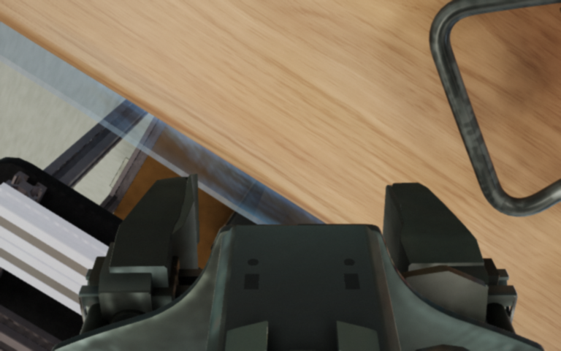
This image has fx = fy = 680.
Relative to the jaws, the side-to-side position of the surface at (496, 14) is 92 millimetres right.
In the left-right direction, the surface at (421, 130) is displaced from the claw by 65 millimetres right.
The approach depth from the fingertips to the surface at (421, 130) is about 129 millimetres.
The Euclidean distance from the gripper fingertips to the surface at (212, 31) is 153 millimetres.
